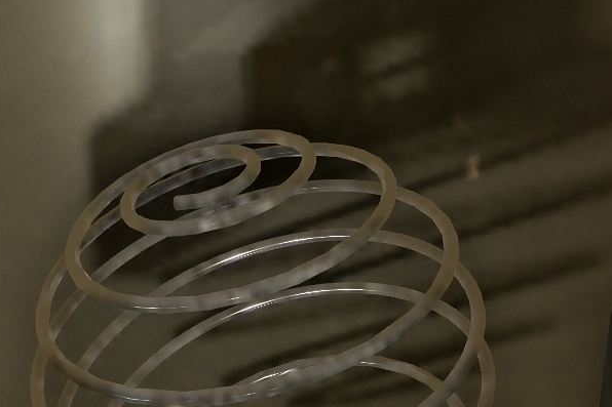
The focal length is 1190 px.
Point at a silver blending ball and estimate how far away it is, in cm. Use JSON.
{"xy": [267, 293], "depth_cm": 11.1}
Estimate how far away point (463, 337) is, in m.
0.165
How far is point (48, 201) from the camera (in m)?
0.158
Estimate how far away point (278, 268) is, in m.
0.161
